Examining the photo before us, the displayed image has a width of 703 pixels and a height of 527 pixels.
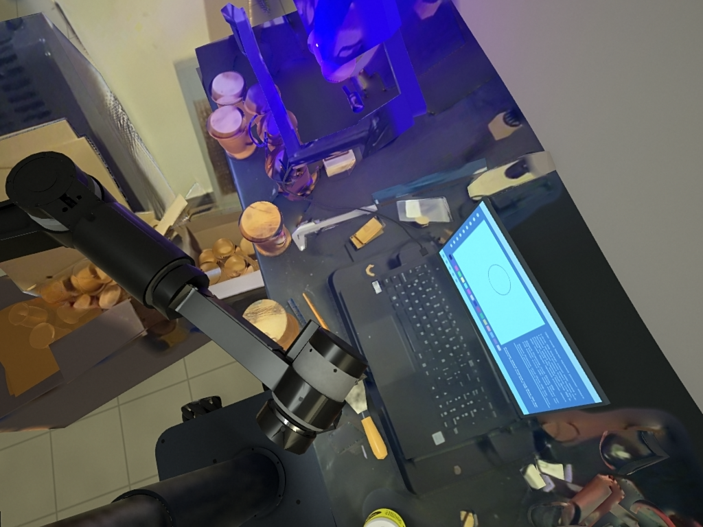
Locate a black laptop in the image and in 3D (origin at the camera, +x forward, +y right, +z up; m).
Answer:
[472, 317], at (0.819, 0.237, -0.105)

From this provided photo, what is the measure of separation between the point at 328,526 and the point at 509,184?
1045 millimetres

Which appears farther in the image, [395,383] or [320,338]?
[395,383]

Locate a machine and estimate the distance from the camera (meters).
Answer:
(368, 137), 0.845 meters

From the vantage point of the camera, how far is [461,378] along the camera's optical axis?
801 millimetres

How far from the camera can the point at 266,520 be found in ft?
4.002

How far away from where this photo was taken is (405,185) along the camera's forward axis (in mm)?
970

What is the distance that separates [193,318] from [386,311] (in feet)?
1.673

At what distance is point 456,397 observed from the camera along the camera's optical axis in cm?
79.1

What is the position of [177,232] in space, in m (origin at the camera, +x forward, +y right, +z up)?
(1.532, -0.636, 0.114)

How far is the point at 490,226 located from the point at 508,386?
304mm

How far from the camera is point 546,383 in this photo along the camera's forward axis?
2.205ft

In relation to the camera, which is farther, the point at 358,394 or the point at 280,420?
the point at 358,394

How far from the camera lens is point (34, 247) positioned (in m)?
0.516

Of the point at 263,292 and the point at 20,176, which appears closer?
the point at 20,176

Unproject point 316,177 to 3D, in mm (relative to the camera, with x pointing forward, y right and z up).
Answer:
(1005, -85, 206)

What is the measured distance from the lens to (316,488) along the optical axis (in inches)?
48.29

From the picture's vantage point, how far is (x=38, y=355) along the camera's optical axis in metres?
1.612

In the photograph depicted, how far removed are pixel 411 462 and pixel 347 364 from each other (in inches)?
20.06
